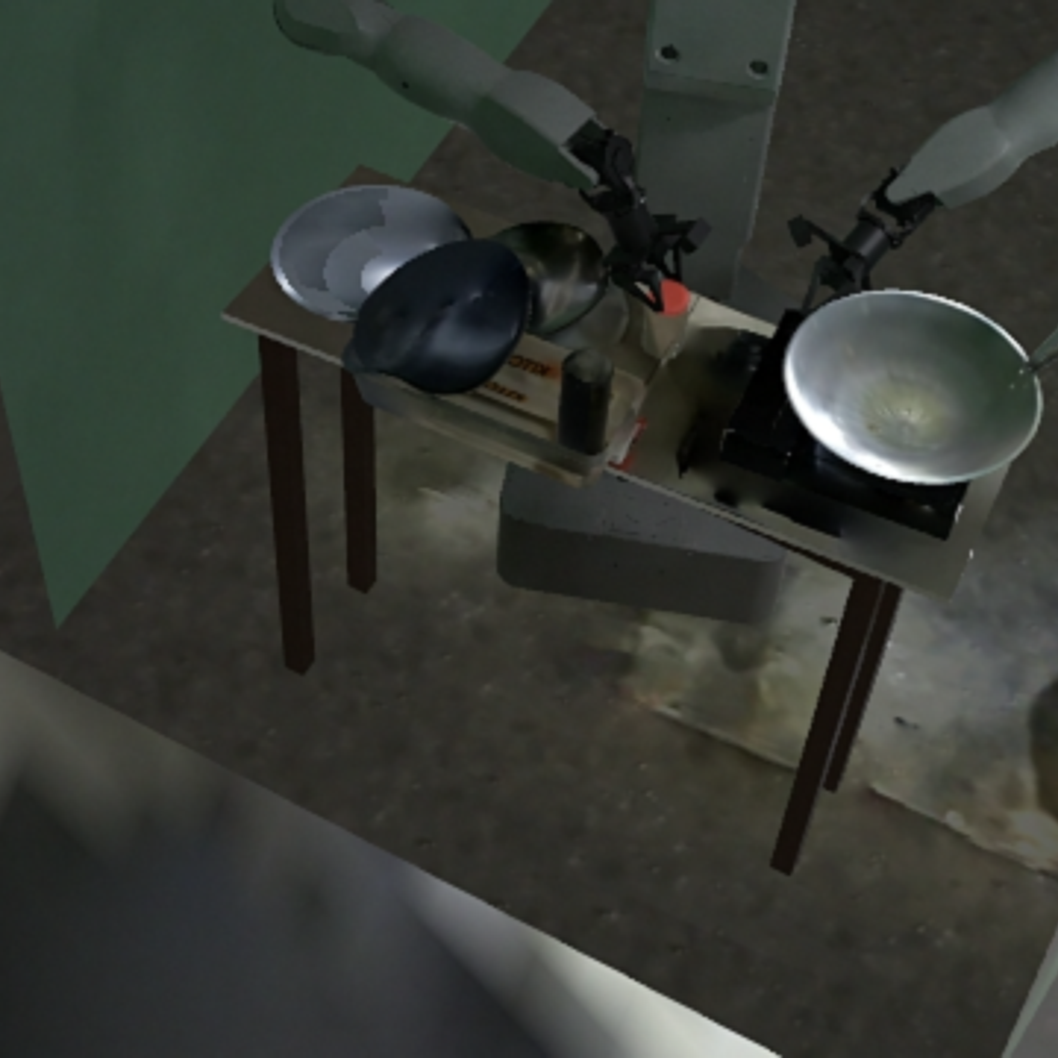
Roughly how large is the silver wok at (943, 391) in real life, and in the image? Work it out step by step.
True size ≈ 33.6 cm
Endpoints: (785, 364), (1042, 409)
Size in the image = √((1042 - 785)² + (409 - 364)²) = 261 px
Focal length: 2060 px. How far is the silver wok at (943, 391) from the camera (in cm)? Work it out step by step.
Depth = focal length · true size / size in the image = 2060 · 33.6 / 261 = 265.2 cm
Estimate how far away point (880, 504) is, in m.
2.689
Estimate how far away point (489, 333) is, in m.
2.740
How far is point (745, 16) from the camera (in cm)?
265.3
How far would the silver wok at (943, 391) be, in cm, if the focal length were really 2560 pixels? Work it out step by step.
Depth = focal length · true size / size in the image = 2560 · 33.6 / 261 = 329.6 cm
